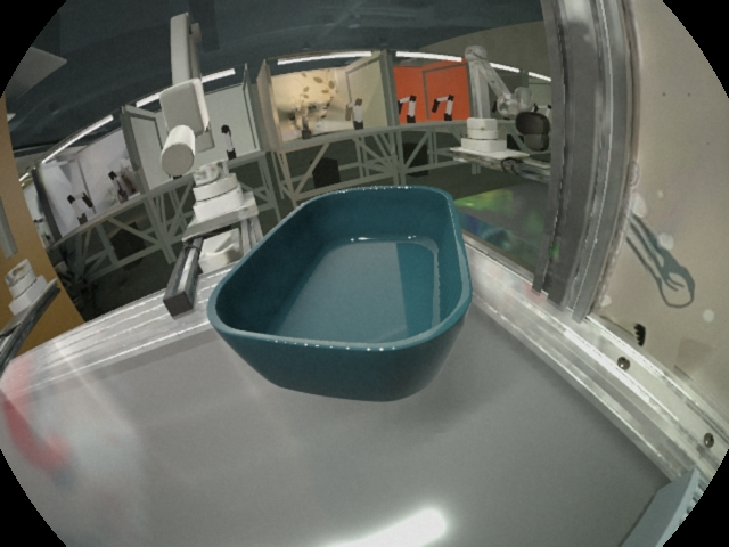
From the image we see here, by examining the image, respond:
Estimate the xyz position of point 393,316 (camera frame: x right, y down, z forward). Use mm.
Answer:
(23, 34, 222)

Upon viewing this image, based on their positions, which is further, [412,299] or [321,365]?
[412,299]

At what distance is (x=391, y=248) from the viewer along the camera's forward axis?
1.045 ft

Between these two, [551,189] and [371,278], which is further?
[371,278]

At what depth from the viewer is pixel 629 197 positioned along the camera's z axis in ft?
0.45

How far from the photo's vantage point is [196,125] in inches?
11.02

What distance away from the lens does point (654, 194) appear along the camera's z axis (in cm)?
11.6

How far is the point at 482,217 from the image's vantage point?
1.308 feet

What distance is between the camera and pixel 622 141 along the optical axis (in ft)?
0.35

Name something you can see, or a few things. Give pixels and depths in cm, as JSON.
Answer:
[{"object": "teal container", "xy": [308, 328], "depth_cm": 22.2}]

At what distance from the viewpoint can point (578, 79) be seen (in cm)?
11.3

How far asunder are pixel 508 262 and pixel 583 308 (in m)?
0.11

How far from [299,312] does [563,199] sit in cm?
24.3

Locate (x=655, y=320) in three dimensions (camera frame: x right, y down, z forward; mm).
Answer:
(235, 38, 134)

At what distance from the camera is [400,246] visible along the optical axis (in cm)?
32.1

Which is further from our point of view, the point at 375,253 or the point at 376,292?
the point at 375,253

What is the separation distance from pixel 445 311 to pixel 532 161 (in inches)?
26.32

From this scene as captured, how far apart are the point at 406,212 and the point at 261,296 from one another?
19.2 centimetres
